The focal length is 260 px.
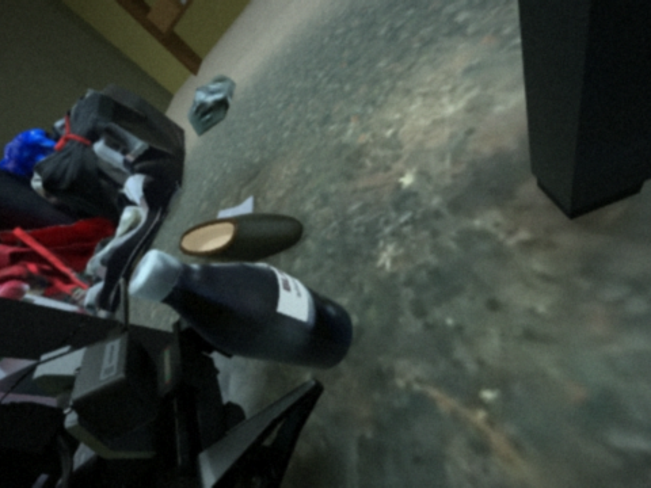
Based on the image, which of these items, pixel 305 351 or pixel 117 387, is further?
pixel 305 351

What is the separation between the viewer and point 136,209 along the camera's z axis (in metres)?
0.758

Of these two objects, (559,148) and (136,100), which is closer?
(559,148)

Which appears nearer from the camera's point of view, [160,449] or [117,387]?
[117,387]

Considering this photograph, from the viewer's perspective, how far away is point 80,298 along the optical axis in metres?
0.783

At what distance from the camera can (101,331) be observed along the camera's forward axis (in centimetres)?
28.7

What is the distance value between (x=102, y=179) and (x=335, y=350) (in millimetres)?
922

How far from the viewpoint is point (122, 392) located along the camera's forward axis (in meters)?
0.125

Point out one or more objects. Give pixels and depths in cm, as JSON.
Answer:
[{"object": "blue plastic bag", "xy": [23, 145], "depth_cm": 72.6}, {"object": "red cloth bag", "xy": [41, 250], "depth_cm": 73.1}, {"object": "dark bottle", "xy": [275, 331], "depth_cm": 17.6}]

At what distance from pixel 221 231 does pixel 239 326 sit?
0.358 m

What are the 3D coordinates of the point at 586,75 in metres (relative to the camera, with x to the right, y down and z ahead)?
(0.101, -0.066, 0.108)

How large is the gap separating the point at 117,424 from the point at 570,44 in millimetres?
269

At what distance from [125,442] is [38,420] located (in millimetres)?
71

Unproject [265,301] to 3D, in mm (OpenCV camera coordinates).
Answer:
(-42, 39, 171)

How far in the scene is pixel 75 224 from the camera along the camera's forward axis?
0.811 meters

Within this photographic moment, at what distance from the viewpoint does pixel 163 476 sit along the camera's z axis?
145mm

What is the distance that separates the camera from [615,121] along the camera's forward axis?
0.420 ft

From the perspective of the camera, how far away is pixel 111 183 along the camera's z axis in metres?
0.786
